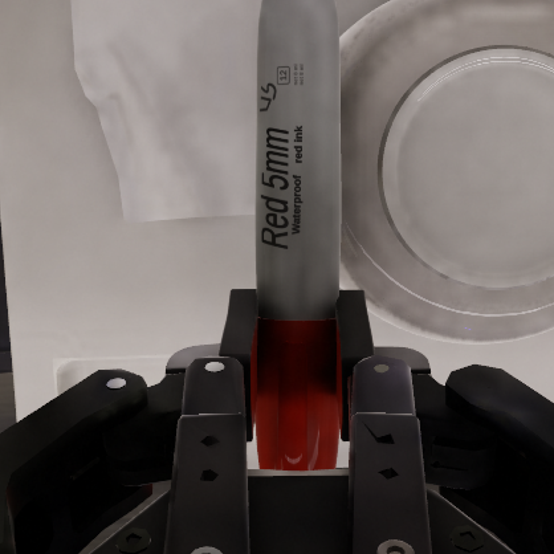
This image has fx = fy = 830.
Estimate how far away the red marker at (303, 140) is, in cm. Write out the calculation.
Actual size ≈ 2.1 cm
Endpoints: (256, 140), (340, 140)
Size in the image = 340 − 256 = 84 px
Distance = focal length × actual size / size in the image = 830 × 2.1 / 84 = 20.8 cm
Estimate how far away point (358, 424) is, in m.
0.141
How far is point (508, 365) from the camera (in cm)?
32.8
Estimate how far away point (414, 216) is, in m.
0.231
